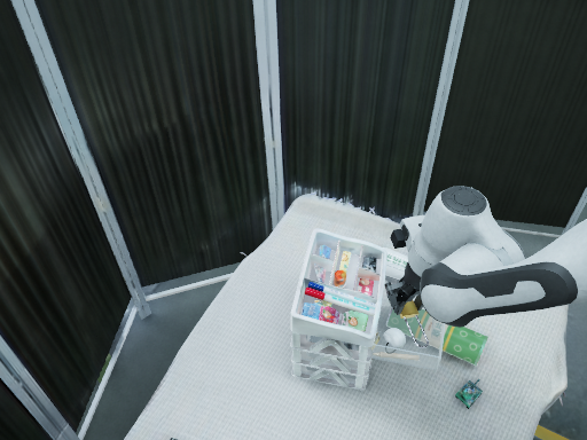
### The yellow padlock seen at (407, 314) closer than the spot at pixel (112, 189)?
Yes

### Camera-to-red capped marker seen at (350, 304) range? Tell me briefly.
Somewhere near 1.16 m.

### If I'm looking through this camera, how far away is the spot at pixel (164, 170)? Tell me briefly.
1.77 m, roughly.

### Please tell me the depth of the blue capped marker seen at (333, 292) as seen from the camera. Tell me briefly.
It's 1.16 m away.

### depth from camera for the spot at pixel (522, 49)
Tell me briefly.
Its depth is about 1.79 m.

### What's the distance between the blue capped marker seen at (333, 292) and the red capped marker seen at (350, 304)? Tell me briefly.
Around 0.04 m, point to point.

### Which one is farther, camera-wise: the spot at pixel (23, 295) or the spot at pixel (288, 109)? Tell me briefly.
the spot at pixel (288, 109)

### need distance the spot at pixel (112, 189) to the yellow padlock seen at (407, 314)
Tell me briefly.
Just about 0.97 m.

